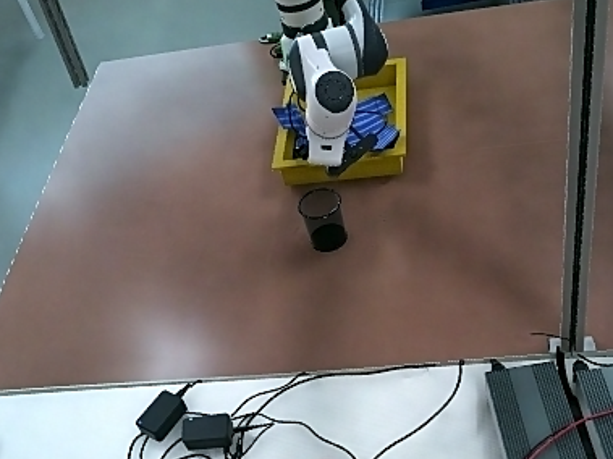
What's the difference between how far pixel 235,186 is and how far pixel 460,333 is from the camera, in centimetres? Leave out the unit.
44

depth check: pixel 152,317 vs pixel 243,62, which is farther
pixel 243,62

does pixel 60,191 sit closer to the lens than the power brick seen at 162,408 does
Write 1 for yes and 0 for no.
0

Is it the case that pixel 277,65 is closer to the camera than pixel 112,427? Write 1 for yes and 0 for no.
0

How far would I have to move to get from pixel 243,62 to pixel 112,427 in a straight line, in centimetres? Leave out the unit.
118

